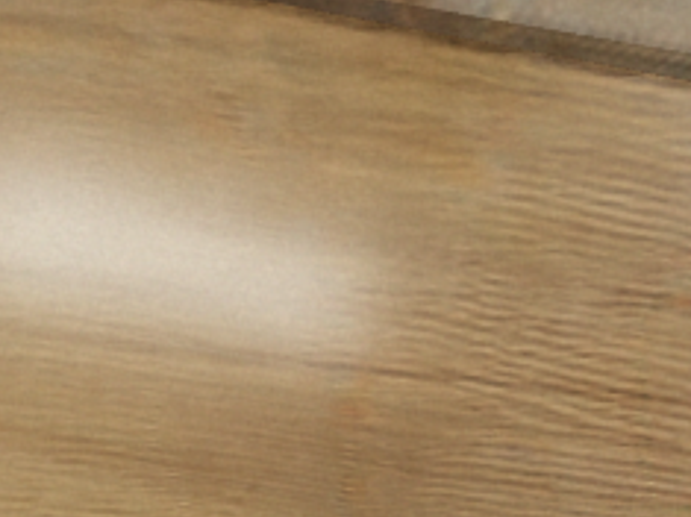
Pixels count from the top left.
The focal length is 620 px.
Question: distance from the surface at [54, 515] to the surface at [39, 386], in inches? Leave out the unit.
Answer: 2.0

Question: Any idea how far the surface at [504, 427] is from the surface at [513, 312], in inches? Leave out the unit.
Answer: 1.7

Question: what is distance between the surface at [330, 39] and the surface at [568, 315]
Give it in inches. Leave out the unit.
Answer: 5.1

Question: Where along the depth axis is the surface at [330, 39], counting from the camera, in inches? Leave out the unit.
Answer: 8.8

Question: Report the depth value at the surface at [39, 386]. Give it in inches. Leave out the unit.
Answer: 8.3

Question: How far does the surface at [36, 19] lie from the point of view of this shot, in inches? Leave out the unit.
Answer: 8.1

